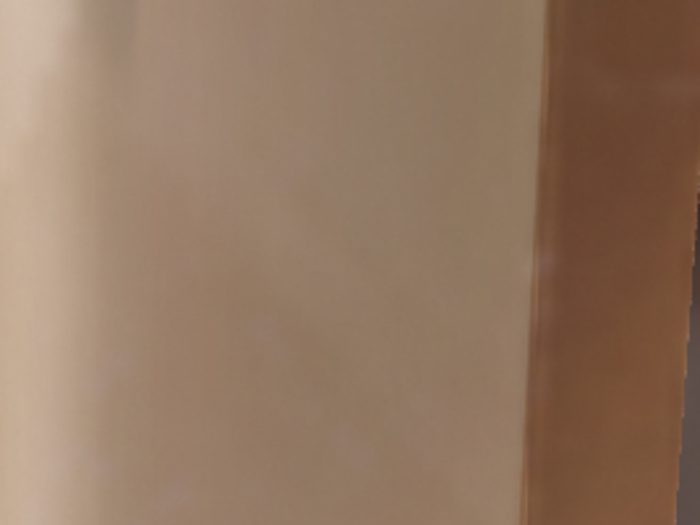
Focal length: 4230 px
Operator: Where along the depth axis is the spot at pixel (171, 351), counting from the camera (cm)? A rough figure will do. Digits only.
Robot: 59
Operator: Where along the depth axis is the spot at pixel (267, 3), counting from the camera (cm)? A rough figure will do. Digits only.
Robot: 52
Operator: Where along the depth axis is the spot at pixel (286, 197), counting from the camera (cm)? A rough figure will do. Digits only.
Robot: 53
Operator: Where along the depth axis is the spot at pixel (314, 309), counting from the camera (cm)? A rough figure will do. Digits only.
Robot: 52
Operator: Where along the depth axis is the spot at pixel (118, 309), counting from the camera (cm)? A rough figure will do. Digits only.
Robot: 61
